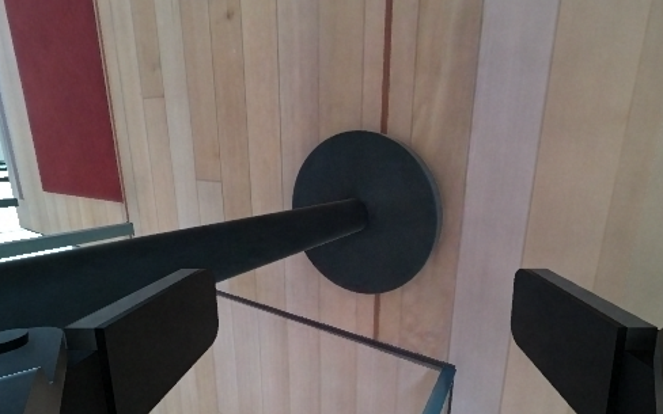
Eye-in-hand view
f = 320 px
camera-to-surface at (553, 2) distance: 16.6 in
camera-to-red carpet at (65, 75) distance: 48.0 in
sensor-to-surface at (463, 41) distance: 19.4 in
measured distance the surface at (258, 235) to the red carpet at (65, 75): 49.7 in
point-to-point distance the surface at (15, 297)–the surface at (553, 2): 25.1 in
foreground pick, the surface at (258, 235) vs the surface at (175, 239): the surface at (175, 239)
